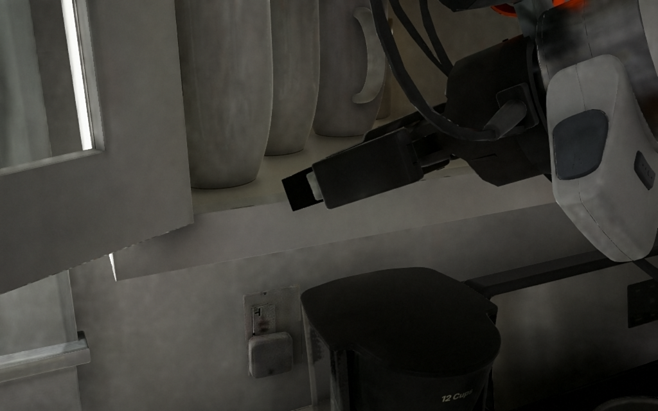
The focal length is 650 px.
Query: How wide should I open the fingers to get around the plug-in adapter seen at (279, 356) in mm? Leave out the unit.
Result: 58
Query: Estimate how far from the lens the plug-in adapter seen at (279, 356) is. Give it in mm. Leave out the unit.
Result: 841
